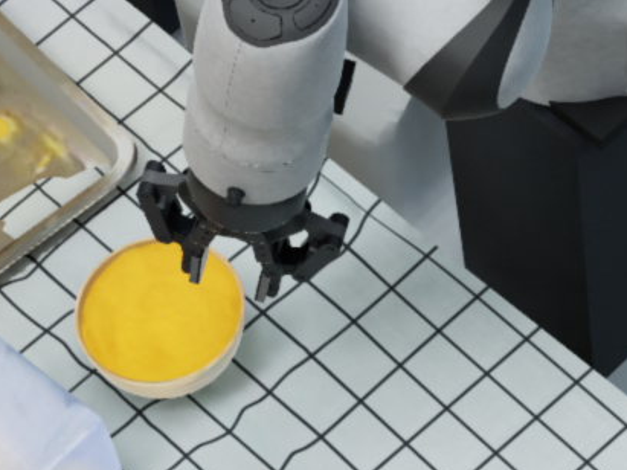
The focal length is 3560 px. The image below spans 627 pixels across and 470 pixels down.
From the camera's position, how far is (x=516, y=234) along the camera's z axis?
269.1 centimetres

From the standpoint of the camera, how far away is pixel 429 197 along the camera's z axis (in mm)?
2869

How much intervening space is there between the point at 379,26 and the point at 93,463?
41.3cm

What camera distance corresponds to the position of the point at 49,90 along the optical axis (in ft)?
8.383

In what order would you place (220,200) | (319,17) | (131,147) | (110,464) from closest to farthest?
(319,17) → (220,200) → (110,464) → (131,147)

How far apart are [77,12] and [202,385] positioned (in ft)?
1.152

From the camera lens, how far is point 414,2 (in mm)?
2069

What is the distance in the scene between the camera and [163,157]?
8.282 feet

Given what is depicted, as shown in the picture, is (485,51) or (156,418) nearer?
(485,51)

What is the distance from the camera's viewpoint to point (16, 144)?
100.09 inches

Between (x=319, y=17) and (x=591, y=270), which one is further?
(x=591, y=270)

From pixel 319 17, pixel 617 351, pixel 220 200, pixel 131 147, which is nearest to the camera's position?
pixel 319 17

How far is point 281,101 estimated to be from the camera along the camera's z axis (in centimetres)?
204.7

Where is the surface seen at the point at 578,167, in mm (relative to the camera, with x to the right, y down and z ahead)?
(188, -48, 2517)

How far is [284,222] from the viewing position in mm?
2195

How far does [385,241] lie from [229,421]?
0.173 m

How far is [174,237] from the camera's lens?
2278 millimetres

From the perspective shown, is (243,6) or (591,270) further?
(591,270)

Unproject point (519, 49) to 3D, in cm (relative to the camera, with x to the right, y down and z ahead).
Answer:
(12.0, -10.8, 207.1)

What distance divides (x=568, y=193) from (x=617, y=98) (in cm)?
9.6

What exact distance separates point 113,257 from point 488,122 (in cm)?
32.4

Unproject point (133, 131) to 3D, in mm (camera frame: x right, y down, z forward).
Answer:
(-128, -73, 2539)

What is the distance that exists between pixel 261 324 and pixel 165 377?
0.329 feet
